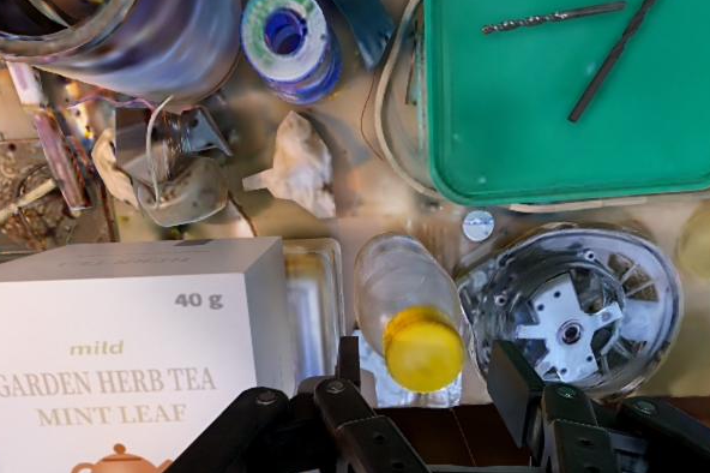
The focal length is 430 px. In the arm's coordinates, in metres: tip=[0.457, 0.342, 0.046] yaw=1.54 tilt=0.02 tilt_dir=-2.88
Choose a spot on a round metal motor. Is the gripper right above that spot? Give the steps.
Round metal motor: pixel (576, 333)
Where the gripper would land: (418, 345)
Gap right in the image: about 0.113 m
Gap up in the image: about -0.027 m (measured parallel to the ground, though from here the point appears above the landing spot)
Image right, in the arm's axes = (cos(yaw), sin(yaw)) = (cos(1.54), sin(1.54)) = (0.031, 1.000)
Image up, in the arm's axes = (-sin(yaw), cos(yaw)) = (-1.000, 0.031)
Move = gap right * image right + gap up * image up = 0.113 * (0.031, 1.000) + (-0.027) * (-1.000, 0.031) = (0.031, 0.112) m
Goal = tip + move = (0.457, 0.342) + (0.031, 0.112) = (0.488, 0.454) m
Distance to move = sqrt(0.031^2 + 0.112^2) = 0.116 m
Lined up (within 0.02 m)? 0.116 >= 0.02, so no
